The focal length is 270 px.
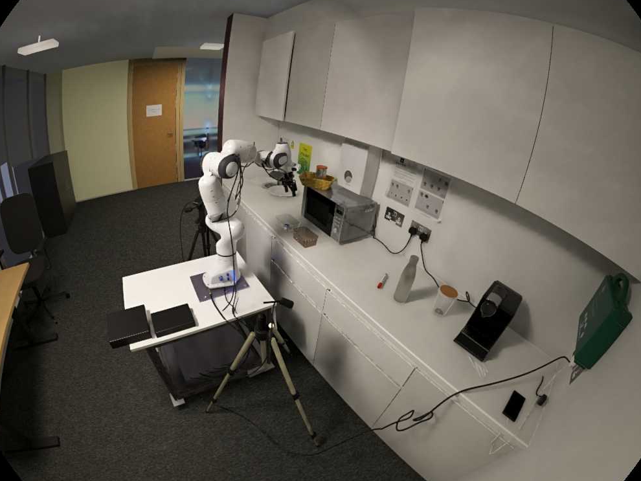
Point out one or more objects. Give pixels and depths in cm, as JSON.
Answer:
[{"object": "silver microwave", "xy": [317, 206], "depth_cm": 172.4}, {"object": "drawer", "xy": [362, 373], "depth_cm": 127.3}, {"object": "coffee machine", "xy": [502, 300], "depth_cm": 92.6}, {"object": "wall cupboard door", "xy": [458, 54], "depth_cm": 76.0}]

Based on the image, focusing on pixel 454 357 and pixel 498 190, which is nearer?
pixel 498 190

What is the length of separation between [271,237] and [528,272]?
1537mm

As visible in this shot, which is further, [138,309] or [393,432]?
[393,432]

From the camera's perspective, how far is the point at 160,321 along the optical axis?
42.53 inches

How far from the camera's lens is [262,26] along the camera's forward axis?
1839 mm

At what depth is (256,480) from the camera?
1.039m

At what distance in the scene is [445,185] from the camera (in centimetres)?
129.3

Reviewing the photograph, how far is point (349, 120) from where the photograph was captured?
136.2 cm

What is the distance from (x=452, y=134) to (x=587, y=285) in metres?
0.927

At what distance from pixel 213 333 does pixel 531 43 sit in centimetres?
235.7

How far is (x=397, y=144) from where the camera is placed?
1108mm

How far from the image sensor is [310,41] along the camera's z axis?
56.38 inches

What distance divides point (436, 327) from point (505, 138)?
85.7 centimetres

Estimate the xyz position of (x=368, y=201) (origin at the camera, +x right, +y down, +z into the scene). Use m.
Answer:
(0.302, -0.246, 1.657)

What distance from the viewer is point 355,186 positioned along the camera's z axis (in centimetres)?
166.1

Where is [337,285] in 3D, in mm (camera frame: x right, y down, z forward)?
(85, 221, 1306)

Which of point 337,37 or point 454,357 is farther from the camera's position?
point 337,37
